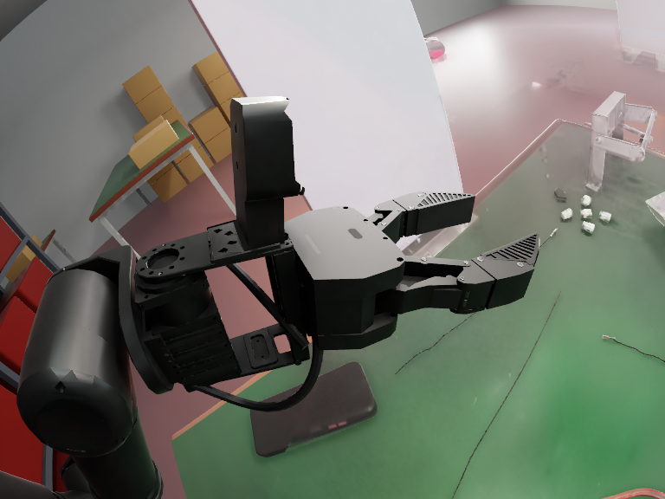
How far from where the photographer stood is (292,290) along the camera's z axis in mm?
187

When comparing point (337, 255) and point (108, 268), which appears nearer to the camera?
point (337, 255)

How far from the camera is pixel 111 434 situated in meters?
0.138

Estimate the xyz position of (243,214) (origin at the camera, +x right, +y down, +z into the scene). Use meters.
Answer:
(-0.045, -0.018, 0.161)

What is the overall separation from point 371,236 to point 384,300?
3.7 cm

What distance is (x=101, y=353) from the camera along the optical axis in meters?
0.151

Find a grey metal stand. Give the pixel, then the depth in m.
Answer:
[618,113], 0.374 m

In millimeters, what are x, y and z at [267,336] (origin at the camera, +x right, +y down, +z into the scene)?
(-49, 65, 238)

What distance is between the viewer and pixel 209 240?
0.593 feet

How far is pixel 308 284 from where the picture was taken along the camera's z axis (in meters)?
0.173

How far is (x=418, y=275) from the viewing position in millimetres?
199

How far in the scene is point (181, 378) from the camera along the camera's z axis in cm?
18.5

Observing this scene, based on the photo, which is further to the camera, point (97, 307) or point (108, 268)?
point (108, 268)

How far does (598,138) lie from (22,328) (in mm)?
2042

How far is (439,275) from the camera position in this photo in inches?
7.74

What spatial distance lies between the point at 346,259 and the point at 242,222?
0.195ft

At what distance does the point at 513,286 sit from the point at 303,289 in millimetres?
130

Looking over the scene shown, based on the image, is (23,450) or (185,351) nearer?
(185,351)
